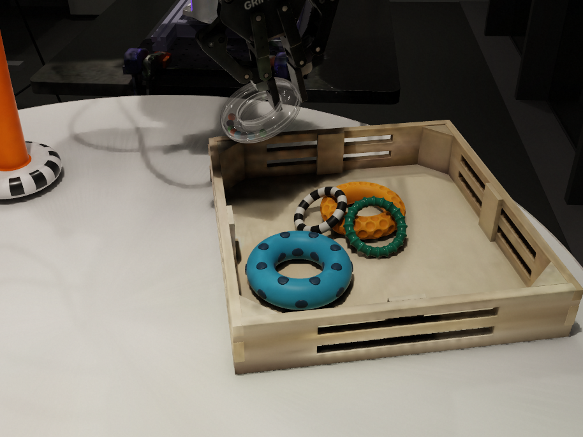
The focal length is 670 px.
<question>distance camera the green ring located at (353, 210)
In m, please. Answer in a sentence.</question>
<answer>The camera is separated from the green ring located at (353, 210) by 0.652 m.</answer>
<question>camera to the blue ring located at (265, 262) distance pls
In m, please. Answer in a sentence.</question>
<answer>The camera is separated from the blue ring located at (265, 262) by 0.597 m.</answer>
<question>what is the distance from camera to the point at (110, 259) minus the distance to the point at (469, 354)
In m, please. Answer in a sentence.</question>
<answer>Taking the point at (469, 354) as the reference, the point at (110, 259) is farther away by 0.097 m.</answer>
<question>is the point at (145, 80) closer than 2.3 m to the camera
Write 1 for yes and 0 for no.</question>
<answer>1</answer>
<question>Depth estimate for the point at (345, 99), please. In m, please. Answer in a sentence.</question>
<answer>The estimated depth of the point at (345, 99) from the camera is 1.035 m.</answer>
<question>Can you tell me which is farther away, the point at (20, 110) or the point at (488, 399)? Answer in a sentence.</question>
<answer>When the point at (20, 110) and the point at (488, 399) are compared by camera distance, the farther is the point at (20, 110).</answer>
